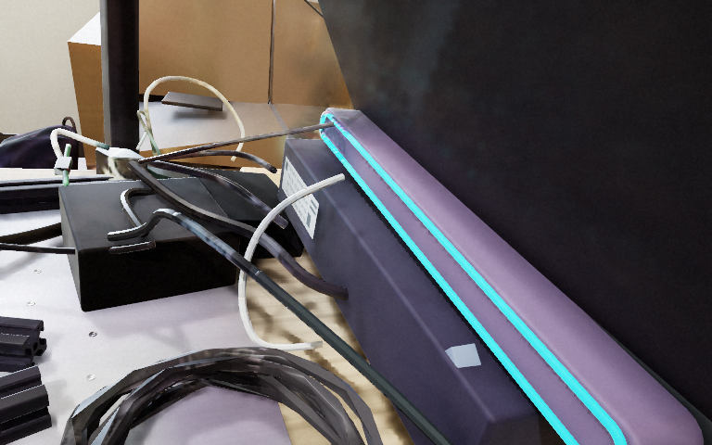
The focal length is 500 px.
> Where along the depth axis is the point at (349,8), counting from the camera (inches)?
13.7 inches.
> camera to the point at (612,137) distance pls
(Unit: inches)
6.7 inches.
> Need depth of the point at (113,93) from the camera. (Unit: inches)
20.5 inches.
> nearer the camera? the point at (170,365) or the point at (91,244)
The point at (170,365).
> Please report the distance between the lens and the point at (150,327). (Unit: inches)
14.0 inches.
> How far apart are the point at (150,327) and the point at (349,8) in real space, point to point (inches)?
10.4 inches.
